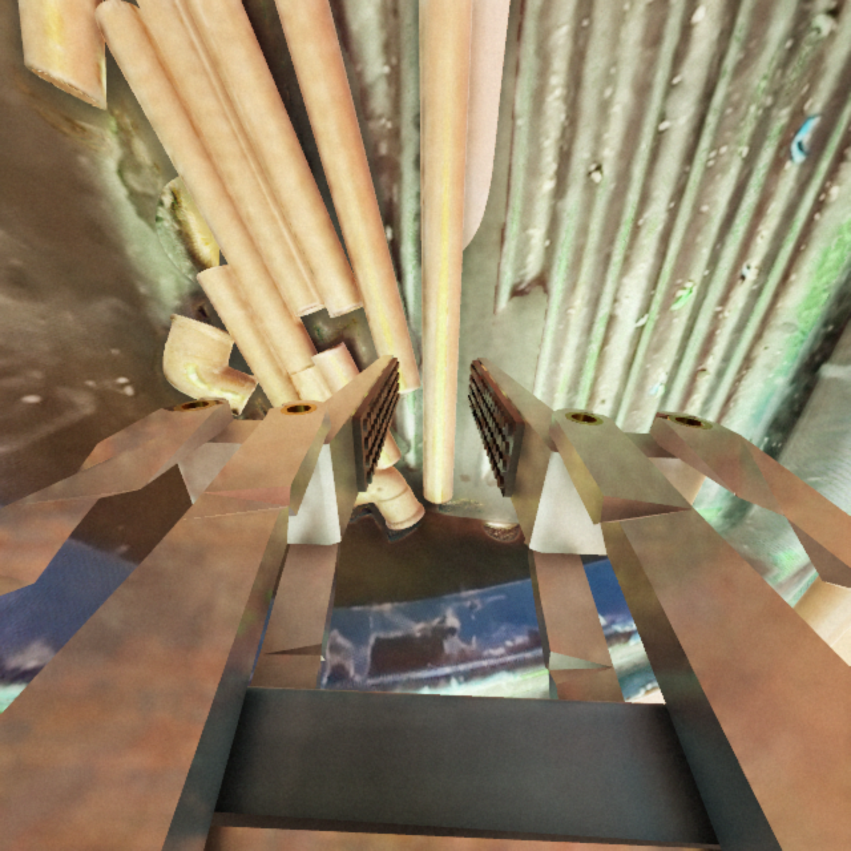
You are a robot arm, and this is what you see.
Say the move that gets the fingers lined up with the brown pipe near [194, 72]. Left 9.3 centimetres, up 11.4 centimetres
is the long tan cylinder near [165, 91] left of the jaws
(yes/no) Yes
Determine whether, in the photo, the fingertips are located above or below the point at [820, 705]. Above
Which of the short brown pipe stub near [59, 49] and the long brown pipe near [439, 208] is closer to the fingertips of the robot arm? The long brown pipe
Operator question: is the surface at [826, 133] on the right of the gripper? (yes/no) Yes
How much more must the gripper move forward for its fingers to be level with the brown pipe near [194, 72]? About 2.5 centimetres
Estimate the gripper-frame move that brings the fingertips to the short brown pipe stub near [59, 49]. Left 13.7 centimetres, up 11.7 centimetres, forward 1.7 centimetres
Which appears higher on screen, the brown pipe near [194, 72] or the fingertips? The brown pipe near [194, 72]
